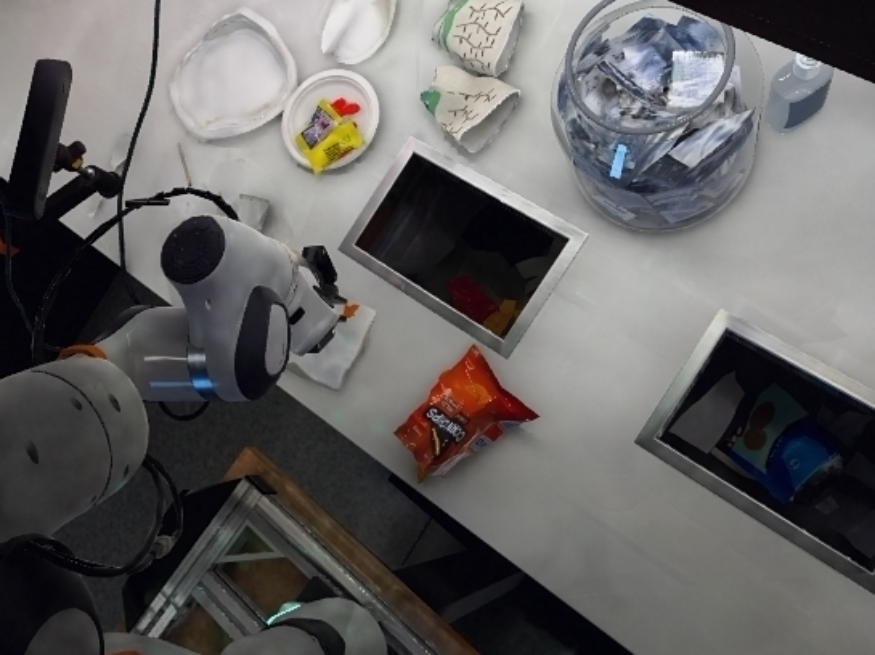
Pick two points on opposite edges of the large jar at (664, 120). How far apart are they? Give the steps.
Real span ≈ 23.3 cm
Opposite edges: (555, 76), (754, 157)
Apparent span = √((754 − 555)² + (157 − 76)²) = 215 px
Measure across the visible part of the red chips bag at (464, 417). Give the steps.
Real span ≈ 13.5 cm
Opposite edges: (416, 460), (500, 385)
Apparent span = √((500 − 416)² + (460 − 385)²) = 113 px
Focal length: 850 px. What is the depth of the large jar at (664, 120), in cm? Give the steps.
Distance = focal length × real span ÷ apparent span = 850 × 23.3 ÷ 215 = 92.1 cm
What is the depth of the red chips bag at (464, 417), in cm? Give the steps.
Distance = focal length × real span ÷ apparent span = 850 × 13.5 ÷ 113 = 101.5 cm
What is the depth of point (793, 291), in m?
0.974
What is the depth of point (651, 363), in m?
1.014
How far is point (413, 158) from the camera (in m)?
1.184
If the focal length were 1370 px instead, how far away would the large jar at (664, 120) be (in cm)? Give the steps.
Distance = focal length × real span ÷ apparent span = 1370 × 23.3 ÷ 215 = 148.5 cm
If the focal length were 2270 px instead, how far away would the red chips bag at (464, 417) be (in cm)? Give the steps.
Distance = focal length × real span ÷ apparent span = 2270 × 13.5 ÷ 113 = 271.2 cm
